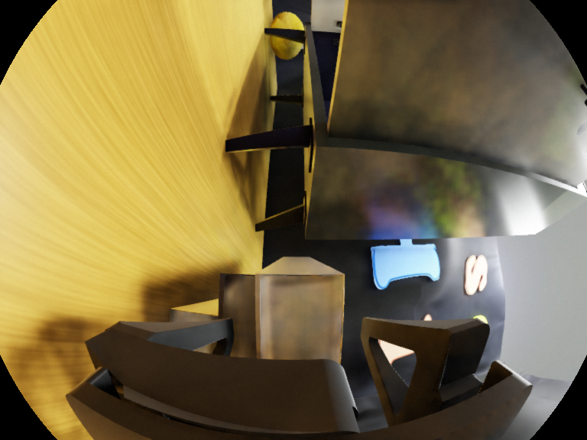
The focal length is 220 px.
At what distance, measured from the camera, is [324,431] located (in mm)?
23

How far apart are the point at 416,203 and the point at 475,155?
0.141m

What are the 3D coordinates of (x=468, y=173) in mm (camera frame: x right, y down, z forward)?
(269, -72, 262)

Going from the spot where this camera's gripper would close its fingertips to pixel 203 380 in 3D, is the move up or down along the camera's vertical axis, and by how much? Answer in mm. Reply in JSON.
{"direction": "up", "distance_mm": 30}

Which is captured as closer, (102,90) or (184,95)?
(102,90)

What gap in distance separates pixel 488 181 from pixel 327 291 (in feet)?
1.220

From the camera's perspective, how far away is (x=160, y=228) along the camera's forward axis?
13.6 centimetres

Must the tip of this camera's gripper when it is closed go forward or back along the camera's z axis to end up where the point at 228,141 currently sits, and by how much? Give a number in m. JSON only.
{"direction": "forward", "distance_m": 0.154}

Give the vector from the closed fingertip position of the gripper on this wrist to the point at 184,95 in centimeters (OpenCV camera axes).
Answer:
(-9.5, -17.0, 3.3)

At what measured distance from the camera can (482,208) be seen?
363mm

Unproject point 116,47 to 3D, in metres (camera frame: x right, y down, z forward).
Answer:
(-0.093, -0.090, 0.064)

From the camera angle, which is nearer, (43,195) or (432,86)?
(43,195)

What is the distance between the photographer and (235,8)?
8.89 inches

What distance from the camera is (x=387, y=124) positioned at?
23.8 centimetres

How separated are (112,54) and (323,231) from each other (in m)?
0.464

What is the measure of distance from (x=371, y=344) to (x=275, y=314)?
5.5cm

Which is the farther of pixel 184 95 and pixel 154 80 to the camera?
pixel 184 95

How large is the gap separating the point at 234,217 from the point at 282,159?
0.547m

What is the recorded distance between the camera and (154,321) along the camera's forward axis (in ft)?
0.390

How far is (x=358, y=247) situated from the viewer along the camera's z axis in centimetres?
69.2

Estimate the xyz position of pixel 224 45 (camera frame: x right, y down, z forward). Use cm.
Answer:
(-9.1, -22.9, 21.9)

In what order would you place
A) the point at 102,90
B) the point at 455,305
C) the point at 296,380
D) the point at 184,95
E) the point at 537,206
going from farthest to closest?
the point at 455,305 → the point at 537,206 → the point at 184,95 → the point at 102,90 → the point at 296,380

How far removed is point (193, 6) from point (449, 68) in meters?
0.252

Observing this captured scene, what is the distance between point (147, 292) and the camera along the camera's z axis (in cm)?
11.6

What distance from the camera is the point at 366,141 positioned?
0.250 meters

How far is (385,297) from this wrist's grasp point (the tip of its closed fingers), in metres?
0.660

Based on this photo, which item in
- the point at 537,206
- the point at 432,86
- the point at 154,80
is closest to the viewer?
the point at 154,80
